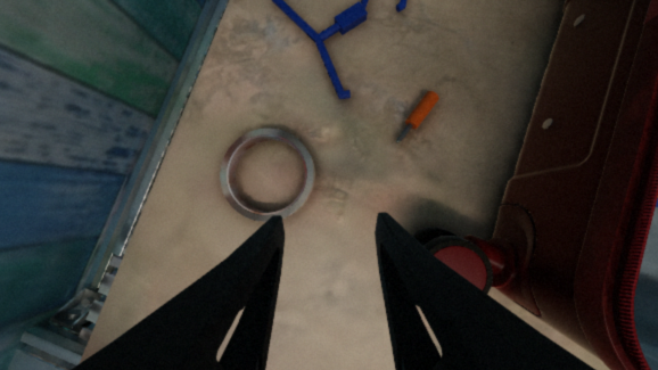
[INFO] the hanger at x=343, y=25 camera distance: 0.229 m
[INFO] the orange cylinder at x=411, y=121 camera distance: 0.215 m
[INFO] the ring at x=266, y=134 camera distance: 0.218 m
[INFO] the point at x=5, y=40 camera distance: 0.157 m
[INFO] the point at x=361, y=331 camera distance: 0.217 m
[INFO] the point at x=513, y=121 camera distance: 0.224 m
